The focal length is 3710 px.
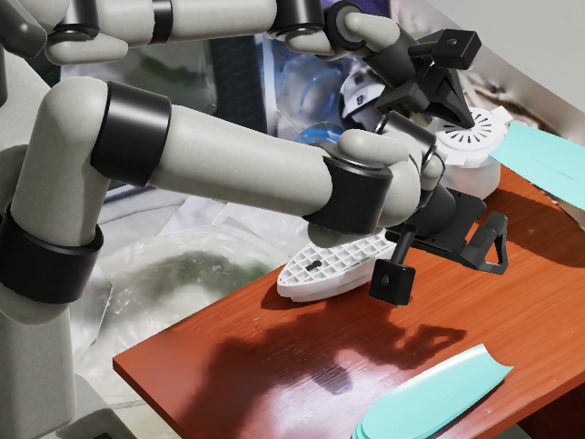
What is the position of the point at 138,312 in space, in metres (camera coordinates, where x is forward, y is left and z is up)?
(4.453, 0.185, -0.111)

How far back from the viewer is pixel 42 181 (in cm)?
340.6

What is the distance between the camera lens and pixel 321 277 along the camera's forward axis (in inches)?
160.11

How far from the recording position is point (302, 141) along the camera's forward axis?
182.05 inches

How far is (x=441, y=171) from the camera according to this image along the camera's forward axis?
3777 mm

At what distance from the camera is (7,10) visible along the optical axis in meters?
3.398

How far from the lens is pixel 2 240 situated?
136.03 inches

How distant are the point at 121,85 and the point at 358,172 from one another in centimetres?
23.9

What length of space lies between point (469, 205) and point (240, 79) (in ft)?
2.384

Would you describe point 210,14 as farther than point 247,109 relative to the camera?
No

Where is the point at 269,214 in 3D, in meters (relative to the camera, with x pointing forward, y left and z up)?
(4.524, 0.028, 0.006)

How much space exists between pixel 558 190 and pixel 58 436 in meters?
0.617

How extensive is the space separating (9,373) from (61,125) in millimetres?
380

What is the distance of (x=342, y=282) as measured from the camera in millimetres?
4071

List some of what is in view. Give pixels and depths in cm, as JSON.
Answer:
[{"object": "teal fan blade", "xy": [477, 367], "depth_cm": 400.0}]

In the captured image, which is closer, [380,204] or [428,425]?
[380,204]

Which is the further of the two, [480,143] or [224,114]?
[224,114]

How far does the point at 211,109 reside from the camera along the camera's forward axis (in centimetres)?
456.3
